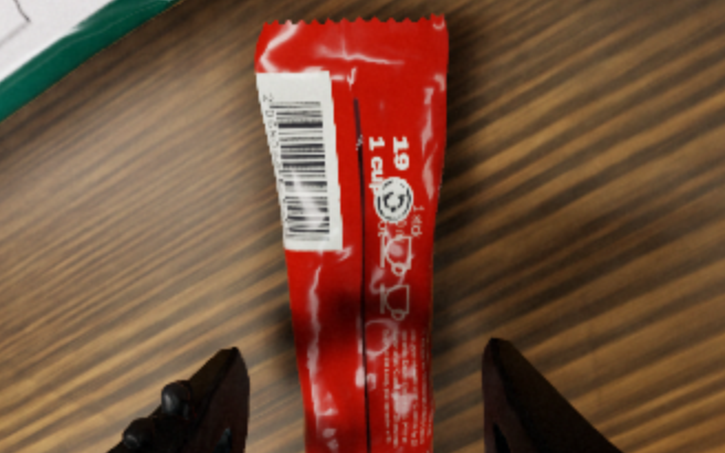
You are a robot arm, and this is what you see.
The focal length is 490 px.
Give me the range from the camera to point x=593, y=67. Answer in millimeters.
88 mm
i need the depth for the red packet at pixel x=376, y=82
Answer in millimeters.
80 mm
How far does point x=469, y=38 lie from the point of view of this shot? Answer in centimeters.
8.7 cm
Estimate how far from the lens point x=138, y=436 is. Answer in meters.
0.063 m
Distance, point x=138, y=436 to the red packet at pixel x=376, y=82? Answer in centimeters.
6.1 cm
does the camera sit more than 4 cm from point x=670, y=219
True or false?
true
